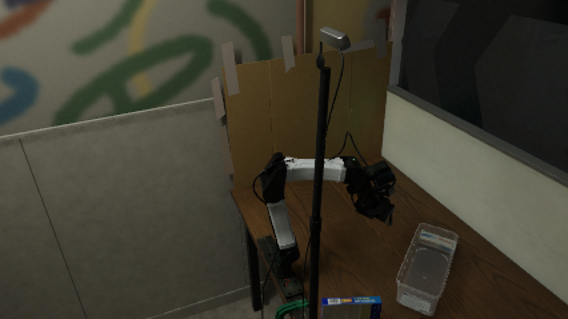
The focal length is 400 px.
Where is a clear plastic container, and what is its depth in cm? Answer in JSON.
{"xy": [414, 282], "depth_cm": 133.3}
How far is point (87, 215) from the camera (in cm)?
168.1
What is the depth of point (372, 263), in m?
1.42
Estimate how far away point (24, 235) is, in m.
1.63
